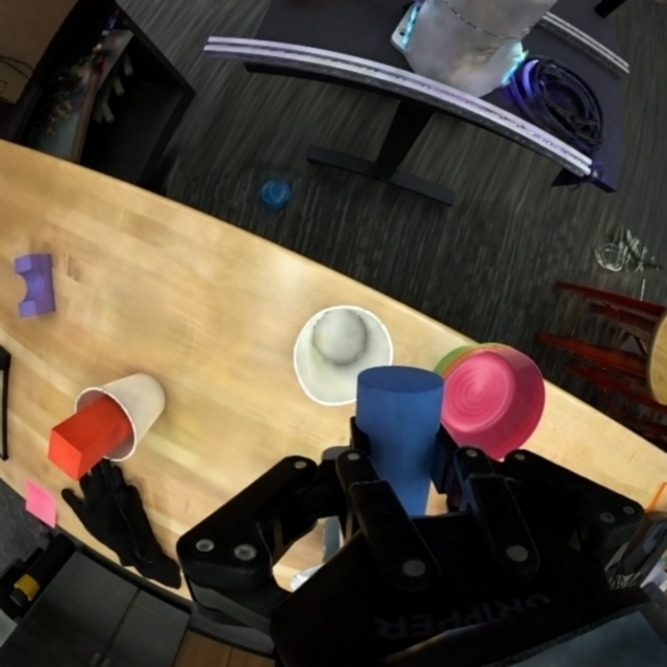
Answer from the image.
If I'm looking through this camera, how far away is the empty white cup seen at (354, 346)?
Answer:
Seen from the camera, the empty white cup seen at (354, 346) lies at a depth of 0.349 m.
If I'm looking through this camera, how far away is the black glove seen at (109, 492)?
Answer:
Seen from the camera, the black glove seen at (109, 492) lies at a depth of 0.380 m.
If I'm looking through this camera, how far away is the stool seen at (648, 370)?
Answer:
Seen from the camera, the stool seen at (648, 370) lies at a depth of 0.700 m.
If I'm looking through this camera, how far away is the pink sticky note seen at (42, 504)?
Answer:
Seen from the camera, the pink sticky note seen at (42, 504) lies at a depth of 0.406 m.
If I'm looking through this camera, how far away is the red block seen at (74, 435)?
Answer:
Seen from the camera, the red block seen at (74, 435) lies at a depth of 0.221 m.
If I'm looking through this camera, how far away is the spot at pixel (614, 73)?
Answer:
Seen from the camera, the spot at pixel (614, 73) lies at a depth of 0.346 m.
